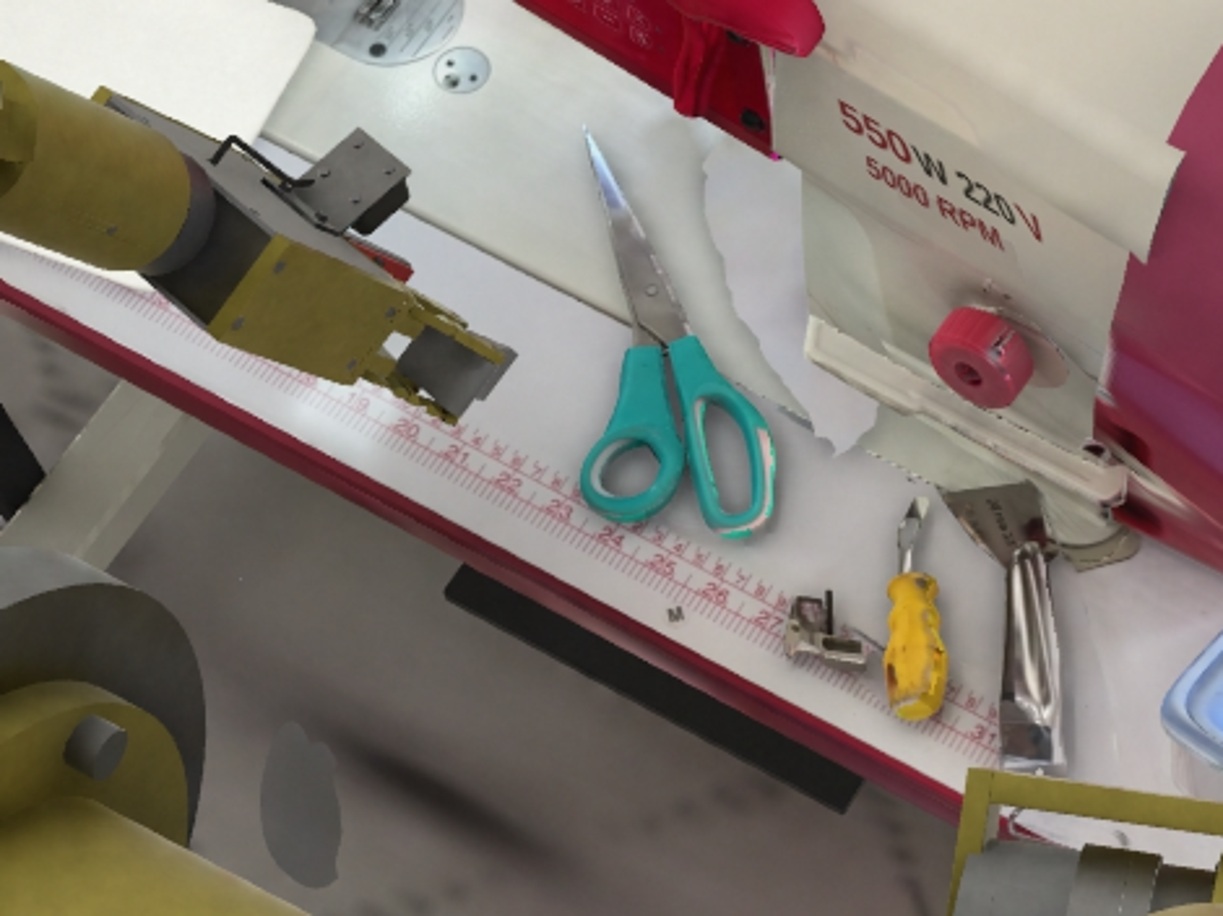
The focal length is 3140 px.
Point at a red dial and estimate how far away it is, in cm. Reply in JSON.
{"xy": [982, 373], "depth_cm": 120.1}
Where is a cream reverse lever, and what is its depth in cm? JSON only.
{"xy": [995, 435], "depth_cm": 124.1}
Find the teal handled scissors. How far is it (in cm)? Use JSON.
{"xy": [646, 417], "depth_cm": 131.2}
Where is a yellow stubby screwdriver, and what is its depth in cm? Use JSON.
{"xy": [906, 646], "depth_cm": 125.2}
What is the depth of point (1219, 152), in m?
1.087
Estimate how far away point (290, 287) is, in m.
1.027
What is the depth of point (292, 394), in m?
1.326
